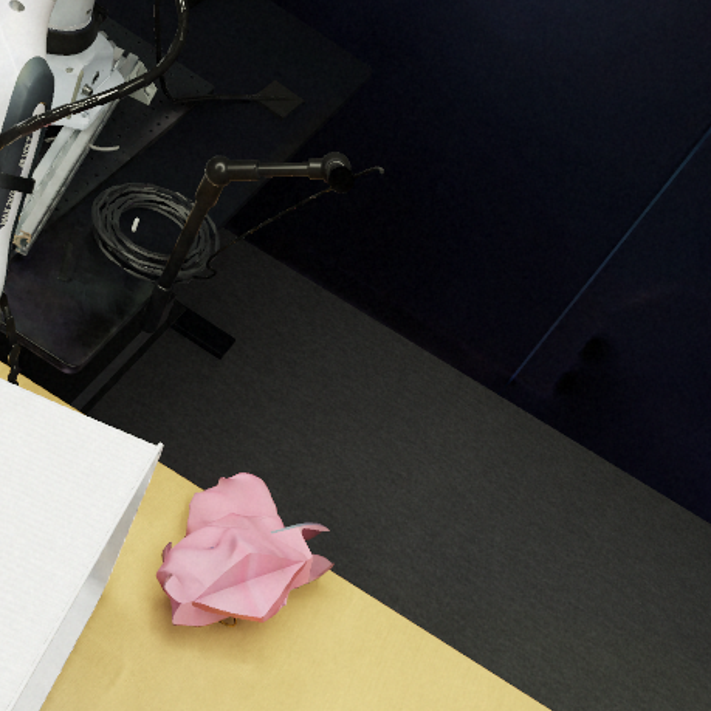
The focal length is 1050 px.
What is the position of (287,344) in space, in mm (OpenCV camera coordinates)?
(-168, -22, 2599)

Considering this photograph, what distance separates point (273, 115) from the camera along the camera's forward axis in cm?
181.9

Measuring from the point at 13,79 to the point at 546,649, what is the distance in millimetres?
1798

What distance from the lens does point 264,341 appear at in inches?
101.29

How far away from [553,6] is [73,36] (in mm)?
1123

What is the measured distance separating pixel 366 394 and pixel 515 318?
16.46 inches

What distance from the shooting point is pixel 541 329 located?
2643mm

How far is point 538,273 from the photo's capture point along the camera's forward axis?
2.554 m

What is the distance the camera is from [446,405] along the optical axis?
269.8cm

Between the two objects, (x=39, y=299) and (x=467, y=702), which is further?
(x=39, y=299)

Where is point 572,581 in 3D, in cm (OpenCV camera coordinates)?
(51.8, 54.2, 247.7)

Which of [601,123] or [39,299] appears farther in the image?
[601,123]

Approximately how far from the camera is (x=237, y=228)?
9.091 feet

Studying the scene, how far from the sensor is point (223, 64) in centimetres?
185.5

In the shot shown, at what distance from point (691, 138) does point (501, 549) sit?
0.990 metres

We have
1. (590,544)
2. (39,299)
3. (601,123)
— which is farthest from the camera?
(590,544)

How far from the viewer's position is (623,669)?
7.752 ft

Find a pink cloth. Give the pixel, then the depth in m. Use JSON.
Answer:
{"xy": [226, 528], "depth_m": 1.161}
